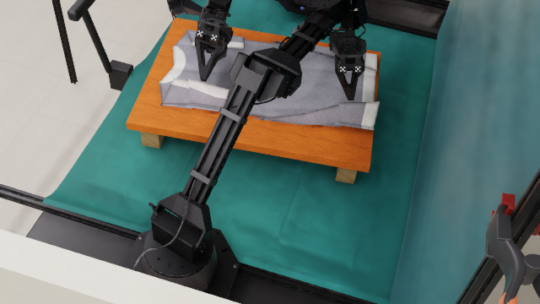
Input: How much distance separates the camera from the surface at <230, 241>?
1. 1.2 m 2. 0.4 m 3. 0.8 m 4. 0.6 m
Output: 1. 1.2 m
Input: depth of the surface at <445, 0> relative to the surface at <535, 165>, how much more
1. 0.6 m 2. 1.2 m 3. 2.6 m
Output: 2. 1.2 m
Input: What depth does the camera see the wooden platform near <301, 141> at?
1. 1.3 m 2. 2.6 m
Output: 1. 1.3 m
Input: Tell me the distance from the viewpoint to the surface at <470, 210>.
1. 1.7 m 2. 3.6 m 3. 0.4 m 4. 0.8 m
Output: 4. 0.8 m
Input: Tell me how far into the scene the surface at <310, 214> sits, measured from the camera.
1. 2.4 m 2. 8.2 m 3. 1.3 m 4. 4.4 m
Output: 3. 1.3 m
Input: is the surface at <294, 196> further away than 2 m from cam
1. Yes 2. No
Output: 2. No
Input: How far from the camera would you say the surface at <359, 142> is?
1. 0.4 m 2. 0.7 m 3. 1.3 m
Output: 3. 1.3 m
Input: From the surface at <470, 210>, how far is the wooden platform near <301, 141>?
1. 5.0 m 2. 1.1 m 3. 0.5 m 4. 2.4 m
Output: 3. 0.5 m
